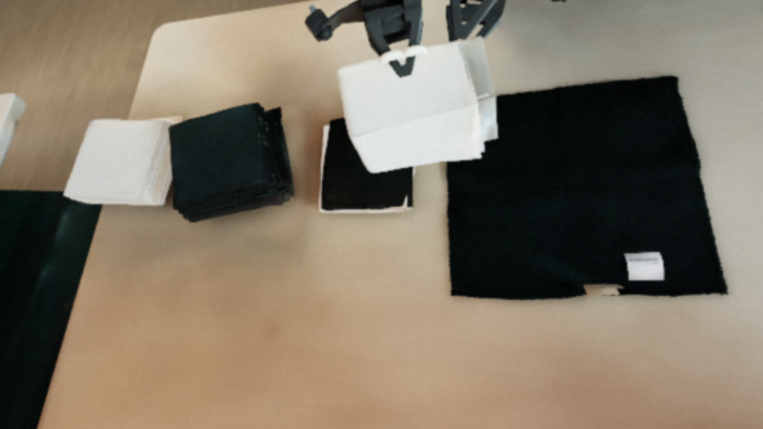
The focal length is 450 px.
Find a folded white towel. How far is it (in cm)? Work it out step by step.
Location: (414, 104)
Endpoints: (344, 117), (495, 94)
Apparent span = sqrt((495 - 344)^2 + (117 - 94)^2) = 153 px
Physical span: about 17.2 cm
Depth = focal length * physical span / apparent span = 450 * 17.2 / 153 = 50.6 cm
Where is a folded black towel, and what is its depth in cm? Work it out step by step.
Location: (238, 155)
Endpoints: (170, 165), (264, 142)
Apparent span = sqrt((264 - 170)^2 + (165 - 142)^2) = 97 px
Physical span: about 14.8 cm
Depth = focal length * physical span / apparent span = 450 * 14.8 / 97 = 68.7 cm
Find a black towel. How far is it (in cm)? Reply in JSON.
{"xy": [596, 230], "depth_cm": 59.0}
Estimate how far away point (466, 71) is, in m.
0.517
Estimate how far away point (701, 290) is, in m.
0.535
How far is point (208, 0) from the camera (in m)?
2.119
